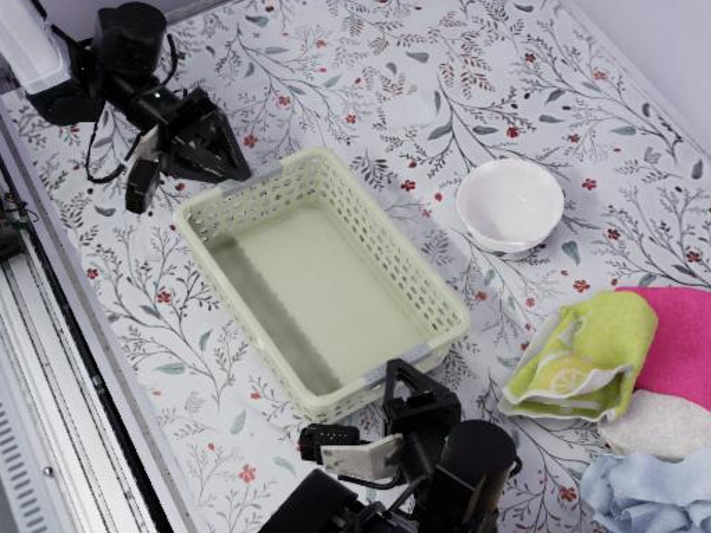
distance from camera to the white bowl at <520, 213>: 1.27 m
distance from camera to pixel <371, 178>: 1.32 m
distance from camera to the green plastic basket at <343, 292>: 1.21 m
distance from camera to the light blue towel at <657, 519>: 1.02 m
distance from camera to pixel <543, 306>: 1.21 m
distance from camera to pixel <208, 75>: 1.43 m
